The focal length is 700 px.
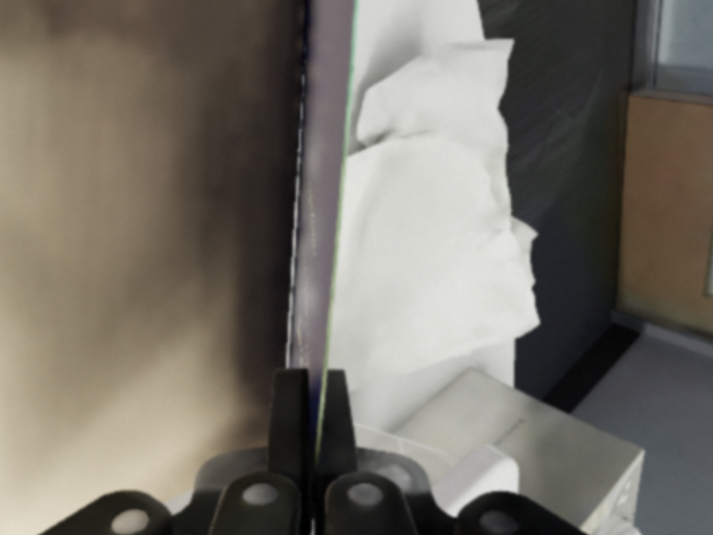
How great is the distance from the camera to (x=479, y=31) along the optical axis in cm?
41.0

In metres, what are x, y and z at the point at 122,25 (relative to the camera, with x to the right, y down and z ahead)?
(-0.071, -0.073, 0.208)

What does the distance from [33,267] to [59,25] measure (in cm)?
7.2

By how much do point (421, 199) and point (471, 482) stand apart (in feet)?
0.472

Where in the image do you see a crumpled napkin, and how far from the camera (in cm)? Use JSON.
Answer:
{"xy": [458, 105], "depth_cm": 34.8}

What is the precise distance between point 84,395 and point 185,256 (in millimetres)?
60

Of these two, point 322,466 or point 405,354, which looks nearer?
point 322,466

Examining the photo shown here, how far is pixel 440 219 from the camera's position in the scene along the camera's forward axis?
1.197 ft

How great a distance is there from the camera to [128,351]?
243mm

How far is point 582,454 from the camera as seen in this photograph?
0.435 m

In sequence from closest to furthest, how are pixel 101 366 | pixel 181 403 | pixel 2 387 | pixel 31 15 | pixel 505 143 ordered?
1. pixel 31 15
2. pixel 2 387
3. pixel 101 366
4. pixel 181 403
5. pixel 505 143

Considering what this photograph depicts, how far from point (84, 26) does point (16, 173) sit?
47 mm

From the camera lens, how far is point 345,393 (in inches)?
5.33

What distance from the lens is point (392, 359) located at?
37.7 cm

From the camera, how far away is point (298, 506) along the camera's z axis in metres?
0.100

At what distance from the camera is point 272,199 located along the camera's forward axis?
0.274 meters

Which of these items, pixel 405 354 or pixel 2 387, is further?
pixel 405 354

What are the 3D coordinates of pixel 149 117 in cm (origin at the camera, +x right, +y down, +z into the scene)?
(-6.7, -4.9, 22.3)
